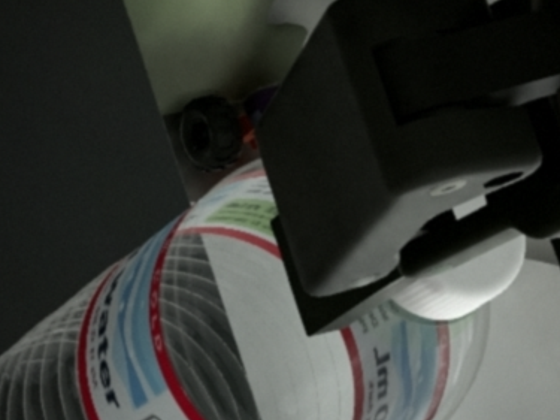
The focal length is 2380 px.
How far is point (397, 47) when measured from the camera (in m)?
0.303

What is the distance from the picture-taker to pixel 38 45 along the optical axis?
61.1 cm

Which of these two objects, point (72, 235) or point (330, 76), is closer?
point (330, 76)

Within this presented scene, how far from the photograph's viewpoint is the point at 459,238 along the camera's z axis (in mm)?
353

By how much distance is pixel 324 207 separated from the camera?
1.075 feet

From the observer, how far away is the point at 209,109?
2.760ft

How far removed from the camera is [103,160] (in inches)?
23.94

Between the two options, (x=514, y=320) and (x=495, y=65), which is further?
(x=514, y=320)

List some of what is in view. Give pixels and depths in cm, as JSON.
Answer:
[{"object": "toy truck", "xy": [211, 120], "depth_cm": 84.0}]

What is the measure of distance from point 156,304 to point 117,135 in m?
0.172

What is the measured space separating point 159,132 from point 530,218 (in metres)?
0.283

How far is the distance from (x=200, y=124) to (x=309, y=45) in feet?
1.764

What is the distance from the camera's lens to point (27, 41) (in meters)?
0.610

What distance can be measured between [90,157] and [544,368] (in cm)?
31.7

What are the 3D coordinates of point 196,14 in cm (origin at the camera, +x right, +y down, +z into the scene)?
(-2.9, -6.8, 83.3)

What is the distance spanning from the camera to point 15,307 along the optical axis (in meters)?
0.584

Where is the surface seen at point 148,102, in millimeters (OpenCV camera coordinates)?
(-34, -28, 619)

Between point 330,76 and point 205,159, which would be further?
point 205,159
